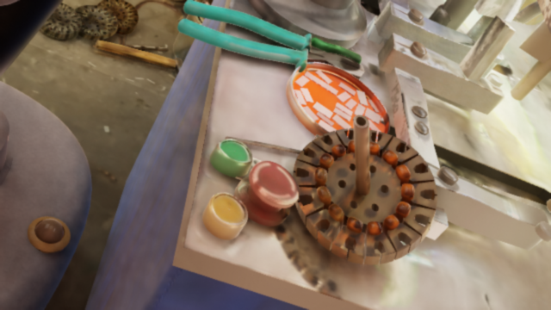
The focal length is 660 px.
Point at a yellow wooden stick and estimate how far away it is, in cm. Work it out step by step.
Pixel: (147, 56)
Endpoints: (95, 43), (175, 64)
Size in the image = √((175 - 95)² + (64 - 43)²) = 83 px
Actual size ≈ 22.0 cm
Depth = focal length · actual size / size in the image = 660 · 22.0 / 83 = 174.9 cm
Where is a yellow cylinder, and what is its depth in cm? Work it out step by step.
Pixel: (219, 213)
Endpoints: (213, 235), (236, 197)
Size in the image = √((236 - 213)² + (235 - 197)²) = 44 px
Actual size ≈ 3.2 cm
Depth = focal length · actual size / size in the image = 660 · 3.2 / 44 = 48.0 cm
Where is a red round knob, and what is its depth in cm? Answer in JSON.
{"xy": [273, 195], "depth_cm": 47.2}
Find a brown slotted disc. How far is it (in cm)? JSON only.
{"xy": [348, 195], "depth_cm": 51.1}
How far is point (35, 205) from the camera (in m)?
1.009
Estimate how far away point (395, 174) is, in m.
0.520
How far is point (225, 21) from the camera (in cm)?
63.8
